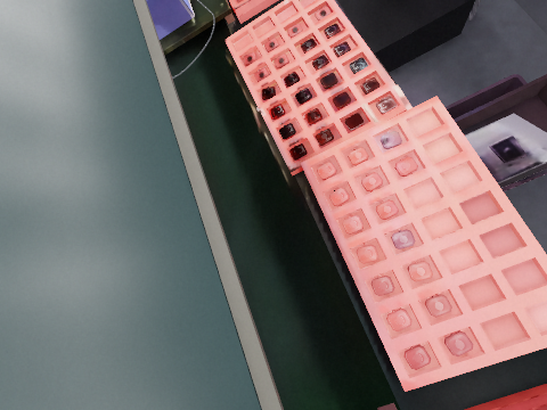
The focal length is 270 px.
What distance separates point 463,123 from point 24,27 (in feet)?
3.89

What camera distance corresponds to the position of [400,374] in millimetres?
503

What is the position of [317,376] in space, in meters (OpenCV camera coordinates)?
(0.100, 0.387, 0.613)

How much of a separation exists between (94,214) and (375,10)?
1.53 m

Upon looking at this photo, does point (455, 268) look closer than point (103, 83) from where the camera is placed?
No

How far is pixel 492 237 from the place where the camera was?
512 millimetres

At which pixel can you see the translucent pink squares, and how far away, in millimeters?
(456, 342), 488 millimeters

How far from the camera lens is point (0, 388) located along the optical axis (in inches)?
11.26

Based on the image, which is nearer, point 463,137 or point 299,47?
point 463,137

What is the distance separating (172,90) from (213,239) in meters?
0.17

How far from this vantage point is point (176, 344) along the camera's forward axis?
23.8 centimetres

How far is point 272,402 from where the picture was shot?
207 millimetres

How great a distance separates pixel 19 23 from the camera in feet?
1.36

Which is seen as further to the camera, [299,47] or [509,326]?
[299,47]

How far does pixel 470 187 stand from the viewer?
52.9 centimetres

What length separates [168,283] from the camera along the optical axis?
253mm

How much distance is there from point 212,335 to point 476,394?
592 millimetres

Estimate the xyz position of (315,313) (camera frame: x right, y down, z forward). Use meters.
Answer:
(0.099, 0.257, 0.641)

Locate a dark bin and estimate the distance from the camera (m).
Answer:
(529,119), 0.945 m
